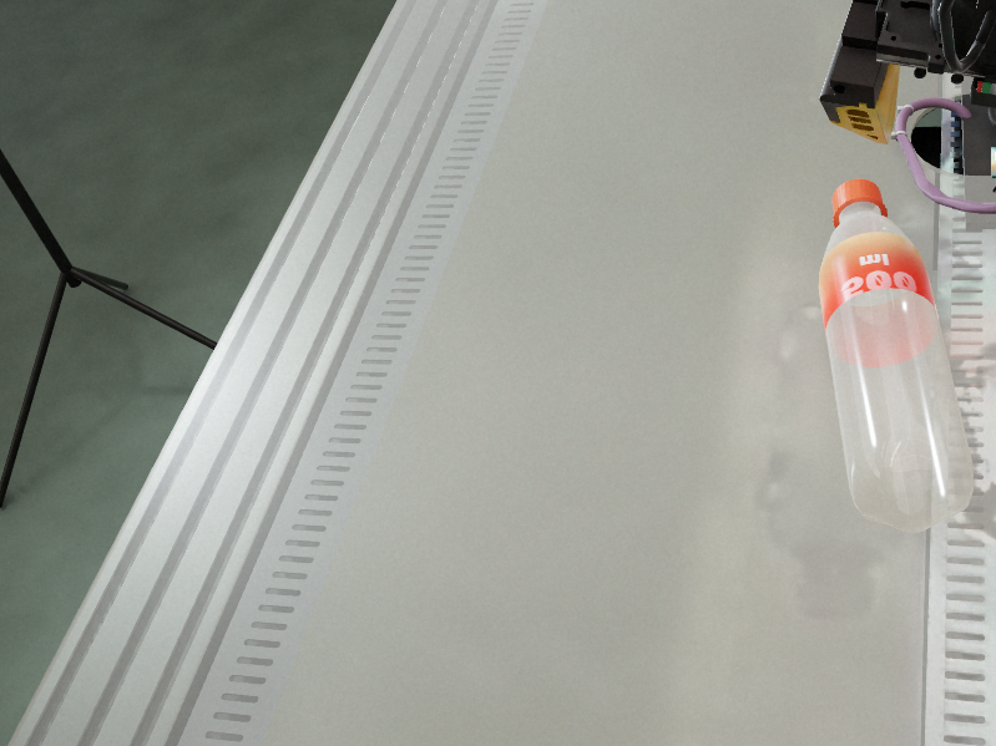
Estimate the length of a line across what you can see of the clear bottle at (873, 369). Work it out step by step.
Real size: about 6.0 cm
Edge pixels: (832, 376), (947, 357)
Size in pixels = sqrt((947 - 832)^2 + (376 - 357)^2) = 117 px
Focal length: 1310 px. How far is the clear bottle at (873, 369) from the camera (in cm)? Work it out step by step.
Depth = focal length * real size / size in pixels = 1310 * 6.0 / 117 = 67.2 cm
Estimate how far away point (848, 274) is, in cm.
72.7
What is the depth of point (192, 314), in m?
2.15
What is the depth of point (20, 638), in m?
1.75
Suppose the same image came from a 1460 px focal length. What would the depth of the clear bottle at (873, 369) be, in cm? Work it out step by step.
Depth = focal length * real size / size in pixels = 1460 * 6.0 / 117 = 74.9 cm
